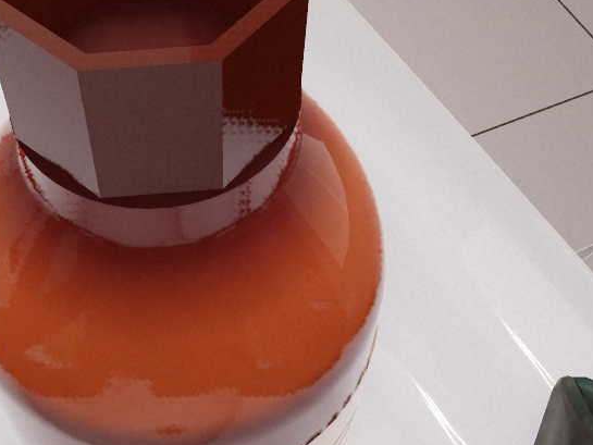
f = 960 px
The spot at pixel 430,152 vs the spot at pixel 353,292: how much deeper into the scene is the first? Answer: 0.09 m
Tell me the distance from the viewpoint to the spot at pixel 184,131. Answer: 0.06 m
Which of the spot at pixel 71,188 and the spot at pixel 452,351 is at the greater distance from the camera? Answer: The spot at pixel 452,351
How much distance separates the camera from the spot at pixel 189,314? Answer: 0.08 m
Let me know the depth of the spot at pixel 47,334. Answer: 0.08 m
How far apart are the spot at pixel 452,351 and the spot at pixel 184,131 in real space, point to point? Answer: 0.10 m
